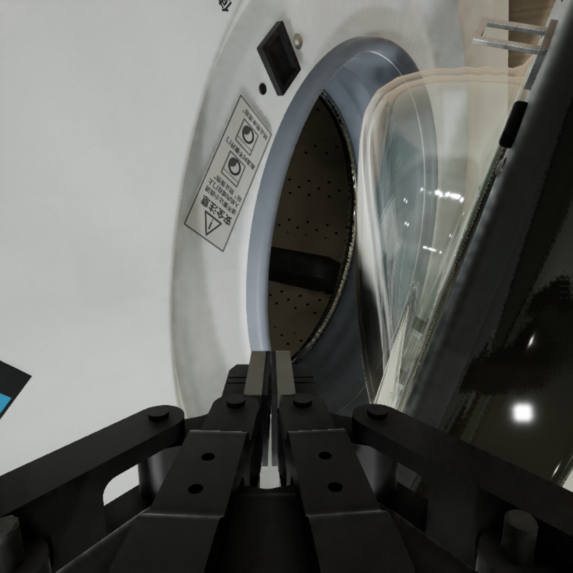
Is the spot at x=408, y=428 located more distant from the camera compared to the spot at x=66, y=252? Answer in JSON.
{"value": false}

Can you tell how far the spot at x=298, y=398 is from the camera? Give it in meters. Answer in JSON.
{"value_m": 0.112}

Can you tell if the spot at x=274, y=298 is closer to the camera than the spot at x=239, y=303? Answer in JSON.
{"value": false}

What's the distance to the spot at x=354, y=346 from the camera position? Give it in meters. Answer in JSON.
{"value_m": 0.521}

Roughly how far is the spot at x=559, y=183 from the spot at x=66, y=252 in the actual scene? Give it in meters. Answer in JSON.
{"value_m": 0.160}

